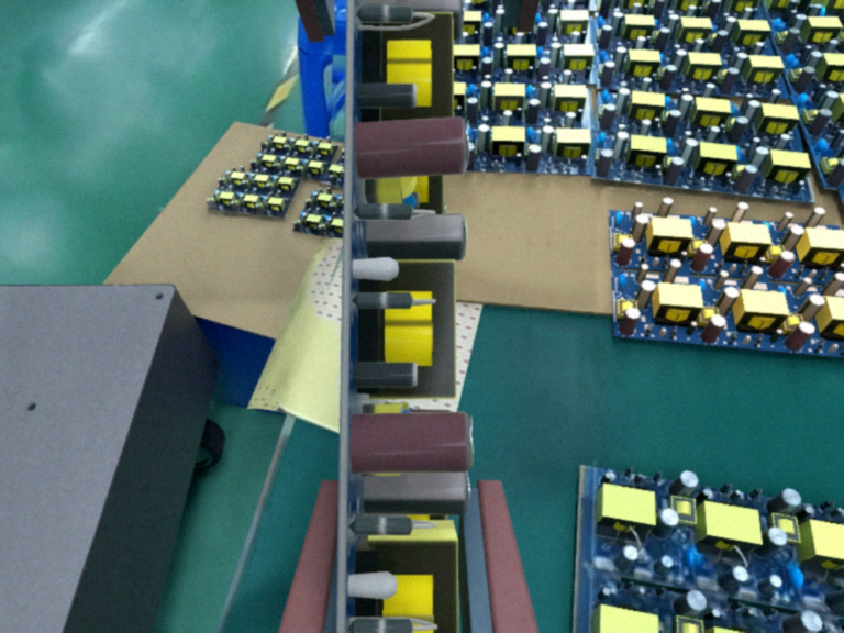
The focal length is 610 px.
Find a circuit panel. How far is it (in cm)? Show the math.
Location: (666, 160)
Endpoints: (595, 123), (803, 147)
Size in the image = sqrt((803 - 595)**2 + (147 - 123)**2) = 209 px
Real size ~ 13.6 cm
Distance = focal length * real size / size in the image = 610 * 13.6 / 209 = 39.7 cm
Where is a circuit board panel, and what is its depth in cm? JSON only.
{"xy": [402, 484], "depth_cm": 9.8}
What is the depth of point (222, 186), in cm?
102.5
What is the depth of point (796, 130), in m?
0.41
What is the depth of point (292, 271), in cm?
92.4
